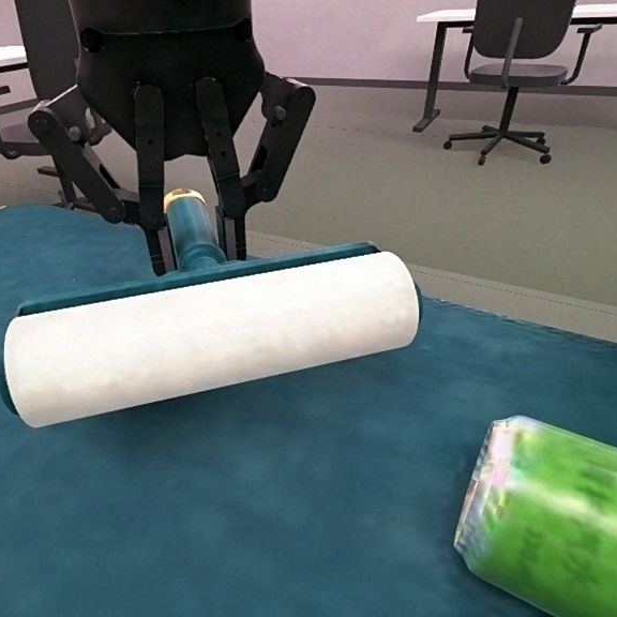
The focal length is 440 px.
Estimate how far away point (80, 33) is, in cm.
17.7
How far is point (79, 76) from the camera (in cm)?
18.5
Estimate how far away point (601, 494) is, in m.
0.126
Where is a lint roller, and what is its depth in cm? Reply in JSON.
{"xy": [356, 312], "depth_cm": 17.5}
